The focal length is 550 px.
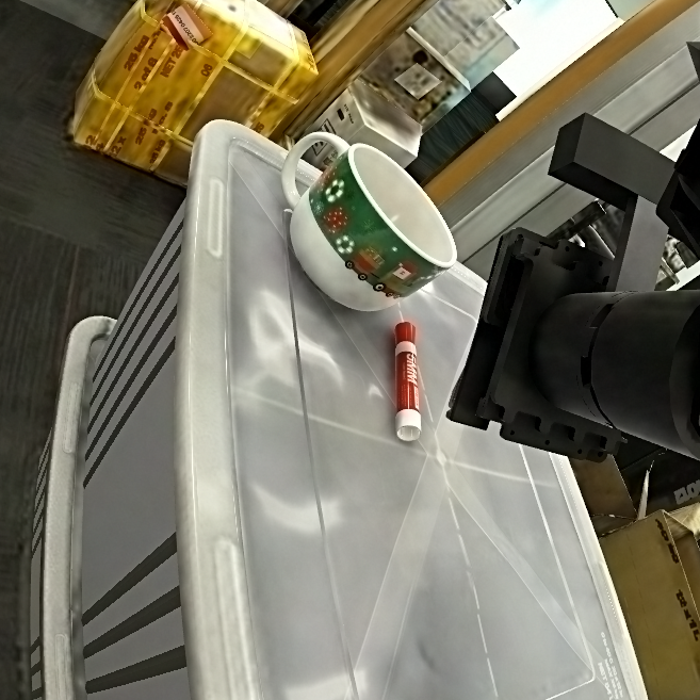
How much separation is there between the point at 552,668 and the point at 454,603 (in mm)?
121

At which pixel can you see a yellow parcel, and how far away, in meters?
(181, 43), 1.102 meters

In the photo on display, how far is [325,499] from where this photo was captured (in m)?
0.306

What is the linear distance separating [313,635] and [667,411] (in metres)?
0.193

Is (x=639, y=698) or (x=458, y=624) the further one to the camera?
(x=639, y=698)

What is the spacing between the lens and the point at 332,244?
37.6 centimetres

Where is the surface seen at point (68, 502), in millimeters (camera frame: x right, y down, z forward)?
(-281, 146, 481)

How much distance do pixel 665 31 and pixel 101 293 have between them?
107.7cm

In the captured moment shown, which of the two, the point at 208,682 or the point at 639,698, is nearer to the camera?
the point at 208,682

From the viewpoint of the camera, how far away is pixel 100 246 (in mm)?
1112

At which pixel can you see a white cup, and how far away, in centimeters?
(344, 214), 36.5 centimeters

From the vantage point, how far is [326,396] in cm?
35.9

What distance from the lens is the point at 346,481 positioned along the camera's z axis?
0.328 metres

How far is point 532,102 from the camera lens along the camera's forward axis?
0.794 meters

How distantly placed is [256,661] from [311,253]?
0.271m

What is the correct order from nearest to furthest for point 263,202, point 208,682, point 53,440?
point 208,682 → point 263,202 → point 53,440

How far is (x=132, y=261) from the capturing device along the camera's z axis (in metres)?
1.157

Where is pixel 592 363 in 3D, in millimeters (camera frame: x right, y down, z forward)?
(87, 4, 184)

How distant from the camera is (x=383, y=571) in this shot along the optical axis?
1.002 feet
